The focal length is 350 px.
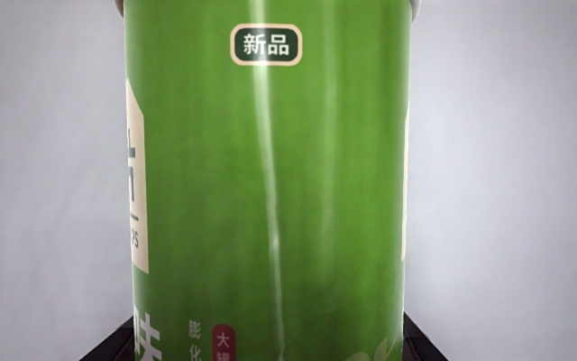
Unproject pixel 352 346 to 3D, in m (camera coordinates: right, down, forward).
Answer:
(0.011, 0.029, 0.062)

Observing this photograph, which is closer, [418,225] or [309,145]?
[309,145]

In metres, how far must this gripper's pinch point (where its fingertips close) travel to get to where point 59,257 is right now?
0.10

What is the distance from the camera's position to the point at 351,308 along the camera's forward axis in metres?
0.06

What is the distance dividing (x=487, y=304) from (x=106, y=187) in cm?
16.2

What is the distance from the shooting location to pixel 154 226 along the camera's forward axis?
0.06 m

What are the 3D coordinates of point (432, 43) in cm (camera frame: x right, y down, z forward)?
(5.6, -5.3, 13.6)

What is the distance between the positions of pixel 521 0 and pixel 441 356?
13.3 cm

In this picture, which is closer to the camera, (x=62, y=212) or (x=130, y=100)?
(x=130, y=100)

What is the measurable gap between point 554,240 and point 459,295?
0.04 m

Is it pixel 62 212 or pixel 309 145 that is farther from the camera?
pixel 62 212

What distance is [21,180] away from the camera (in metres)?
0.14

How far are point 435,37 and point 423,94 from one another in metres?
0.02

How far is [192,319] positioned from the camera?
5.9cm

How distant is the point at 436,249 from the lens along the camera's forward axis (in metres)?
0.14

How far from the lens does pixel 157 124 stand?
0.06 meters

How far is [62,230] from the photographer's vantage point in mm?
142

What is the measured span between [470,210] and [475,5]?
80 mm

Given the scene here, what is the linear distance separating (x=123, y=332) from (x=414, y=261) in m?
0.11

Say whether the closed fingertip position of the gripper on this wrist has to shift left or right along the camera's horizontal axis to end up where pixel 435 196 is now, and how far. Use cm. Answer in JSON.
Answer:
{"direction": "right", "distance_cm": 6.3}

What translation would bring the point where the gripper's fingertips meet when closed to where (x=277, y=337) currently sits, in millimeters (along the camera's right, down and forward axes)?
(2, -17, -49)

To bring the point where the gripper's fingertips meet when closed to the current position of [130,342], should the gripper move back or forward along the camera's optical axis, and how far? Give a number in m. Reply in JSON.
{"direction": "back", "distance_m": 0.019}

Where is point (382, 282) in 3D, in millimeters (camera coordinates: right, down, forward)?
(18, 19, 66)

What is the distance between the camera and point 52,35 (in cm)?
13.6

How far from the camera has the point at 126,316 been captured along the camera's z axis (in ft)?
0.47
